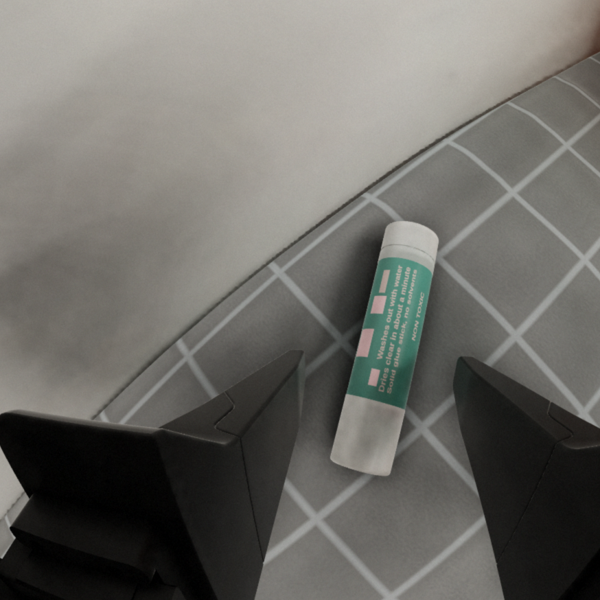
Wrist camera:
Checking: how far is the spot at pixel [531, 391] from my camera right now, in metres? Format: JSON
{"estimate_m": 0.074}
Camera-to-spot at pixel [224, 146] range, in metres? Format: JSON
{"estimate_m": 0.100}
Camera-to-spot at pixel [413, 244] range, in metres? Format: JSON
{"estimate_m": 0.121}
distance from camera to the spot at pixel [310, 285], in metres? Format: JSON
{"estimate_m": 0.143}
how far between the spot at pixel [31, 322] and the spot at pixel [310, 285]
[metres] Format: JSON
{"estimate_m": 0.095}
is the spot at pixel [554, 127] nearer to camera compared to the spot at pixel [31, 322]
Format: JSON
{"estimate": false}
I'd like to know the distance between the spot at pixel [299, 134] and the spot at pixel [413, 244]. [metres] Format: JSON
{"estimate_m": 0.050}
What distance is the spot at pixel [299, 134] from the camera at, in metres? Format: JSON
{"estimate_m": 0.114}
